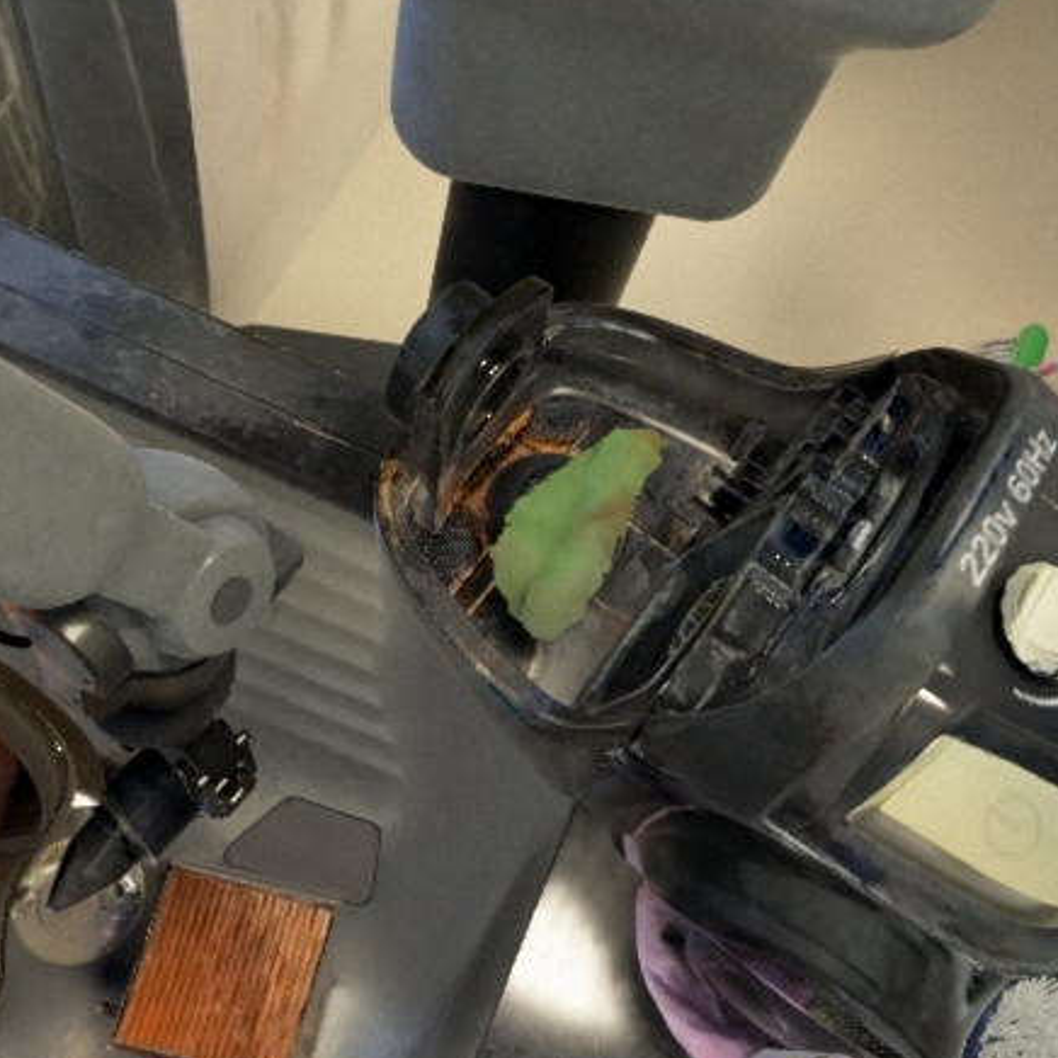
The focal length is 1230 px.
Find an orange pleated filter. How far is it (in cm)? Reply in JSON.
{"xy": [234, 1022], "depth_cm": 73.5}
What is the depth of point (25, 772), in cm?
79.5
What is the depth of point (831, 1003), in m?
0.51
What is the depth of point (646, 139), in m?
0.61
